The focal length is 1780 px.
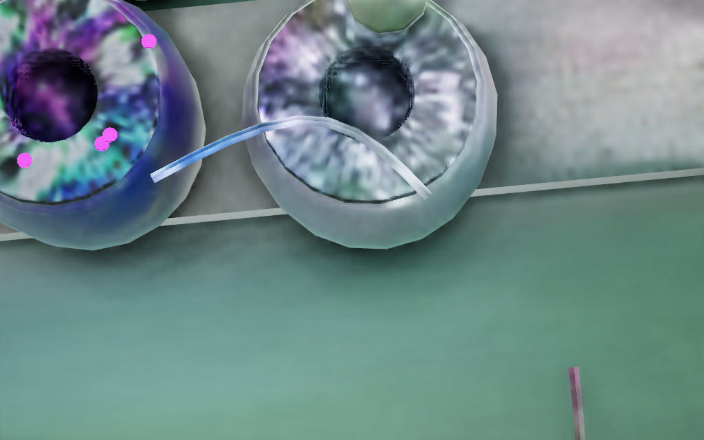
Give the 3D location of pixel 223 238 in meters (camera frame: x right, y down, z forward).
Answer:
(-0.029, 0.004, 0.398)

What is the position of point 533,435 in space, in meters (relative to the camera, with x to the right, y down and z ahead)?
(0.040, 0.047, 0.389)

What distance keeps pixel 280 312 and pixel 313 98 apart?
0.069 metres

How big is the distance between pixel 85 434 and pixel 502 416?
0.092m

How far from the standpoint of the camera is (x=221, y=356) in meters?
0.394

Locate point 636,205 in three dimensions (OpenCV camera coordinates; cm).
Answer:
(6.3, -0.3, 39.5)

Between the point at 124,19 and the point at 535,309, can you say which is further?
the point at 535,309

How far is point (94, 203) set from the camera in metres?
0.346

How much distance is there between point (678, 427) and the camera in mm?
388

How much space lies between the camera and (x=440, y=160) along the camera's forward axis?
0.340m

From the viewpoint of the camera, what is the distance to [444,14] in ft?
1.139

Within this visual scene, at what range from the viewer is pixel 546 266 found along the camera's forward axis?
39.4 cm

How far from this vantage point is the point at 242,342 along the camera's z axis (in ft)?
1.294

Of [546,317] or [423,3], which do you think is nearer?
[423,3]

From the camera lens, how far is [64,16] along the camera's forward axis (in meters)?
0.347

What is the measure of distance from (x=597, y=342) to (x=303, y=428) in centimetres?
6.7

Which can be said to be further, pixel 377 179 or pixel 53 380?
pixel 53 380

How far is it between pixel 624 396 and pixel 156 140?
4.70 inches

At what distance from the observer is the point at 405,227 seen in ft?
1.164

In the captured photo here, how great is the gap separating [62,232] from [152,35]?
0.044 m
